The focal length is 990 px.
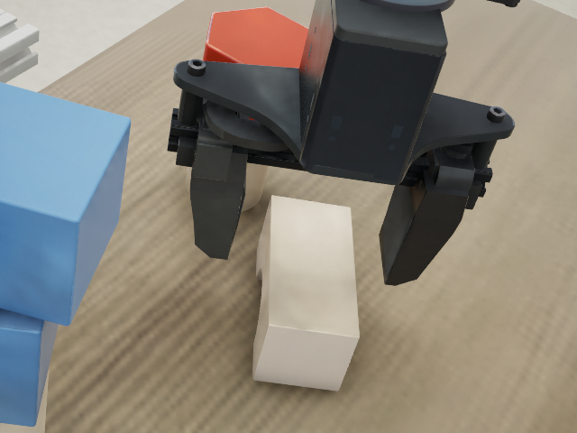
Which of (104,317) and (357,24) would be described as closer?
(357,24)

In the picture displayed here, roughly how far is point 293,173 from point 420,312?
8.4cm

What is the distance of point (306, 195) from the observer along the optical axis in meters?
0.40

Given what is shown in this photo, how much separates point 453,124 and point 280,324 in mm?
81

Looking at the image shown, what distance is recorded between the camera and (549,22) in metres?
0.56

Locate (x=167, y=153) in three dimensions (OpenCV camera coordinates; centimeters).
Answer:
(-5.0, -2.6, 40.5)

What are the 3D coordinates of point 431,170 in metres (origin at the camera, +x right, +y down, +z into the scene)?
(0.043, -0.014, 0.300)

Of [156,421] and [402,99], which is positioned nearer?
[402,99]

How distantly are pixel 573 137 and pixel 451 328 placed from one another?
0.16m

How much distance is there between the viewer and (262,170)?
14.91 inches

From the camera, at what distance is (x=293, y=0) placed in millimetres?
518

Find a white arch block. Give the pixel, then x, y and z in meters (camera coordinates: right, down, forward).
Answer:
[309,255], at (0.007, 0.013, 0.335)

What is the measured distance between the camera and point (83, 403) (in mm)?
307

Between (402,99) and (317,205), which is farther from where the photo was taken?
(317,205)

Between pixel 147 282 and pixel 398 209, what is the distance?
0.09 metres

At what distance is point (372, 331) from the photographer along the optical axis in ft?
1.16

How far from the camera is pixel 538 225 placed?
420 millimetres

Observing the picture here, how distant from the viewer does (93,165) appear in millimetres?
171
